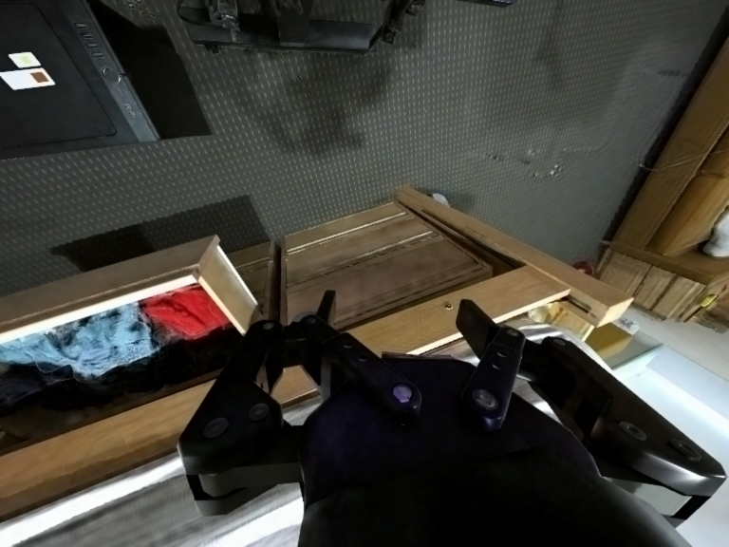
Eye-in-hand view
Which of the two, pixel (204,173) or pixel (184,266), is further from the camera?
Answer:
Pixel (204,173)
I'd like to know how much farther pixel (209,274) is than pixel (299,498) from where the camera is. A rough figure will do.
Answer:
9 inches
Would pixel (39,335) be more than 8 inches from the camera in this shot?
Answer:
Yes
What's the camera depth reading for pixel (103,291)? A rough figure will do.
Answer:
17 inches
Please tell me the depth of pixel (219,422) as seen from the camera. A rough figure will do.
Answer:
2 inches
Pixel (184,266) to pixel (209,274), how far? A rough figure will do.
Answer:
2 inches
